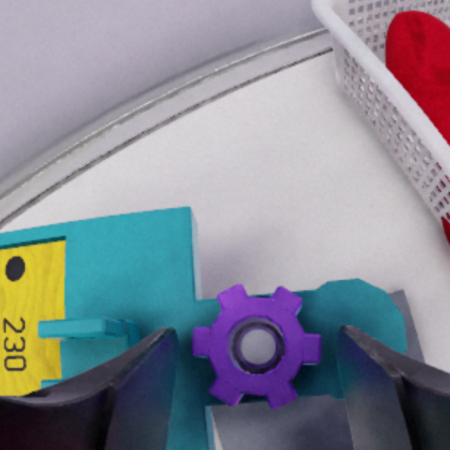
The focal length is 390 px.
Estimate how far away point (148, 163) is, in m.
0.331
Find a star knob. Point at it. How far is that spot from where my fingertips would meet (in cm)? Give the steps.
Where the fingertips would meet: at (257, 324), depth: about 14.3 cm
Star knob: at (232, 302), depth: about 14.6 cm
Forward = object depth - fingertip depth = 14.6 - 14.3 = 0.3 cm
Right of the fingertips: about -0.9 cm
Down from the fingertips: about -0.8 cm
Total distance = sqrt(forward^2 + right^2 + down^2) = sqrt(0.3^2 + (-0.9)^2 + (-0.8)^2) = 1.2 cm
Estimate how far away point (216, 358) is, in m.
0.141
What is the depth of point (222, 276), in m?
0.312
